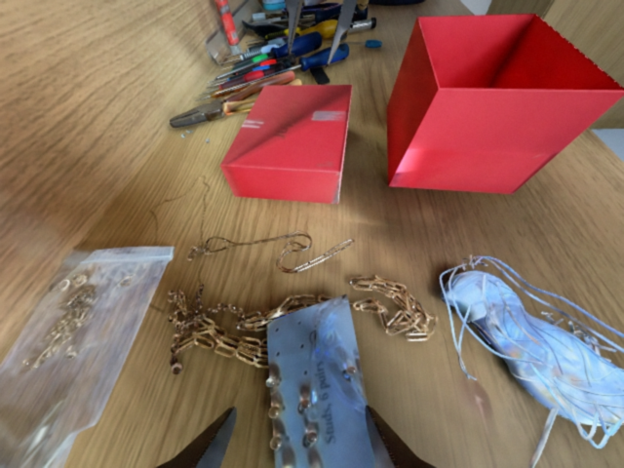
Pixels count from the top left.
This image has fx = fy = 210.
Query: The pliers at (217, 110) closer than 580 mm to the lens?
Result: yes
Query: How far are the pliers at (217, 110) and the open red box at (488, 96) from each other? Use a full sentence.
Result: The 3D distance between the pliers at (217, 110) and the open red box at (488, 96) comes to 269 mm.
Query: How much farther into the scene does the point at (319, 113) lie than the point at (413, 94)? Use a full sentence.
Result: Depth-wise, the point at (319, 113) exceeds the point at (413, 94) by 34 mm.
Query: distance from camera to the open red box at (488, 96)? Use a full sentence.
Result: The camera is separated from the open red box at (488, 96) by 118 mm.
